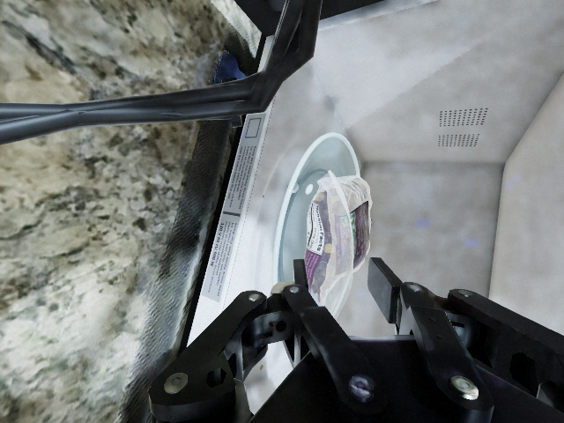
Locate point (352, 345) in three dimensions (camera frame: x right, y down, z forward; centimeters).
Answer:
(2.1, 4.0, 7.7)

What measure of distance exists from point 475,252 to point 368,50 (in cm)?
31.3

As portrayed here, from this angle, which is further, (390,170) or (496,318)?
(390,170)

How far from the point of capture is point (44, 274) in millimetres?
150

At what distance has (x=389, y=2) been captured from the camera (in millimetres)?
184

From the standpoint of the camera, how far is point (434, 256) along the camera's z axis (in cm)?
38.9

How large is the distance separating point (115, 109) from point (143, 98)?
0.010 metres

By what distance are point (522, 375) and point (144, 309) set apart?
0.741 ft

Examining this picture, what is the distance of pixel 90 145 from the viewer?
16.2 centimetres

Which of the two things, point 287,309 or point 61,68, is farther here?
point 61,68

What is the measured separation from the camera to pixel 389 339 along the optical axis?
0.089 metres

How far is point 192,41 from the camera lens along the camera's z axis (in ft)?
0.704

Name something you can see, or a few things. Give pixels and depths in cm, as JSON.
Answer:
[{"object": "food bag", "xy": [339, 234], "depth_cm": 23.3}]

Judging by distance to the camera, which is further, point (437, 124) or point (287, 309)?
point (437, 124)

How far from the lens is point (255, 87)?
95 mm

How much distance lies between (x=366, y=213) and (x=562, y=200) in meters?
0.173

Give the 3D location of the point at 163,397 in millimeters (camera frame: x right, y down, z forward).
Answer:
(-30, 48, 66)

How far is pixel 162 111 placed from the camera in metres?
0.092
